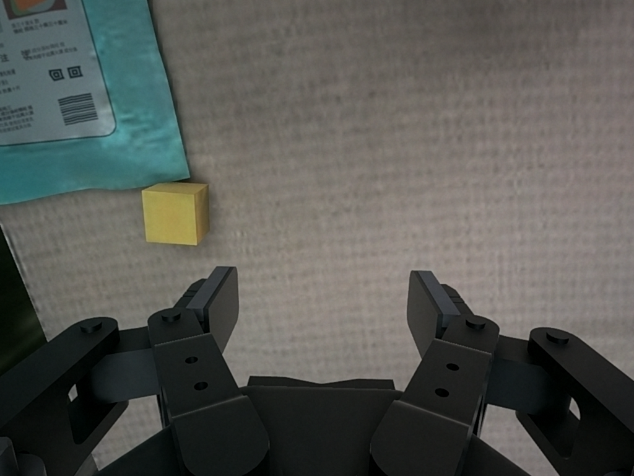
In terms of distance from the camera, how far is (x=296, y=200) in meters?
0.300

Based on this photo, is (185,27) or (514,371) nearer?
(514,371)

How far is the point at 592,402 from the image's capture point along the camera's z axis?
8.1 cm

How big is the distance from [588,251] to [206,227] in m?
0.285

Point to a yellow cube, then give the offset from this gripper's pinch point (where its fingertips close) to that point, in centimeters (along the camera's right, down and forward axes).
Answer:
[188, 202], offset (-8.5, -4.3, 11.2)

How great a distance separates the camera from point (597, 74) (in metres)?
0.270

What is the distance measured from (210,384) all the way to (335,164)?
0.233 m

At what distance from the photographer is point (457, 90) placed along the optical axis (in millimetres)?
275

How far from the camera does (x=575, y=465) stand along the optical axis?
0.086 metres

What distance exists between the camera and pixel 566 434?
3.82 inches

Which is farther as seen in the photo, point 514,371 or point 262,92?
point 262,92

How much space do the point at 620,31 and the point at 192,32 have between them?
276 mm

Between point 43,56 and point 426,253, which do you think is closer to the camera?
point 43,56

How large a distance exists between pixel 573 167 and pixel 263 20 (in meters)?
0.235

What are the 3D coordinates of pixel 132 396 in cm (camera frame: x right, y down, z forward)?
(-4.8, 4.1, 10.6)

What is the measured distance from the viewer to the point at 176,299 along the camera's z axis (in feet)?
1.070

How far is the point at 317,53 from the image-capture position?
270 millimetres

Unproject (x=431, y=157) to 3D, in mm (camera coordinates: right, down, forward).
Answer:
(81, -57, 288)
